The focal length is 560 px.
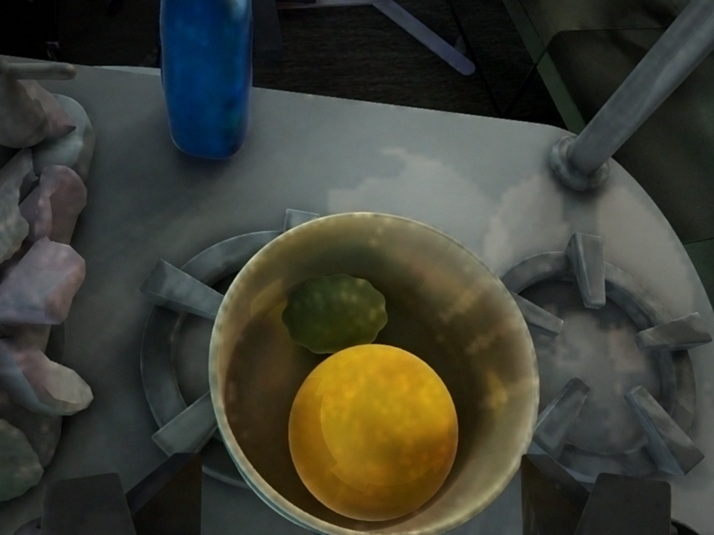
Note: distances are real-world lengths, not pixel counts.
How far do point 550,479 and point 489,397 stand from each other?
144 millimetres

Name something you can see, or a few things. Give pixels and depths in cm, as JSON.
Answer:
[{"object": "blue bottle", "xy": [216, 61], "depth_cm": 26.2}, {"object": "green vegetable", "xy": [343, 301], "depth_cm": 22.8}]

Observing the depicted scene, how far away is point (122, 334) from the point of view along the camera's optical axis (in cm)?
27.4

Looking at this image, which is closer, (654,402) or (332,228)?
(332,228)

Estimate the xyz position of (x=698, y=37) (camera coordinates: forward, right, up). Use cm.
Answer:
(27.6, 17.2, 11.6)

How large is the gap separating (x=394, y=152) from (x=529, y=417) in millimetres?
205

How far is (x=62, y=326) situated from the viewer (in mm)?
269

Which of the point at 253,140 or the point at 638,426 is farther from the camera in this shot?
the point at 253,140

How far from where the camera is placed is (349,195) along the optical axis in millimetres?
337

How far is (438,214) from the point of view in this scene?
34.4 cm

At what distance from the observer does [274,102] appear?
35.8 centimetres

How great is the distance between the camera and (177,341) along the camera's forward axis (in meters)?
0.278

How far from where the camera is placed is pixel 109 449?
25.1 centimetres

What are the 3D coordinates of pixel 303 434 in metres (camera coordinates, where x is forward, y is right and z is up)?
(0.196, -0.019, -0.059)

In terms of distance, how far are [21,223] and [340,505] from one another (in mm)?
173

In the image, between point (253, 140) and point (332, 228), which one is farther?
point (253, 140)

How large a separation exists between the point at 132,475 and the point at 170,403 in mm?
35

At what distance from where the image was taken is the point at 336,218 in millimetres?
226
